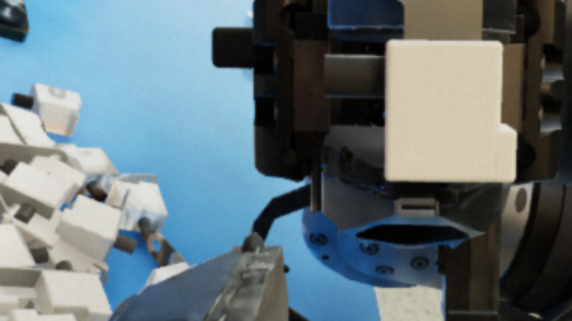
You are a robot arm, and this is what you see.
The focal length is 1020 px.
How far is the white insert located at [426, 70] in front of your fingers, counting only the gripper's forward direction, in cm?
2.8

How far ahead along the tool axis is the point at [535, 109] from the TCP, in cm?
9.8

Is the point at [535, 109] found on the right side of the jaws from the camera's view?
yes

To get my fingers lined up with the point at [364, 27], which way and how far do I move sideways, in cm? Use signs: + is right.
-0.8

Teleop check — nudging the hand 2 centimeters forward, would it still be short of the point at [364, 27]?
yes

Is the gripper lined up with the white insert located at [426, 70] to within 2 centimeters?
yes

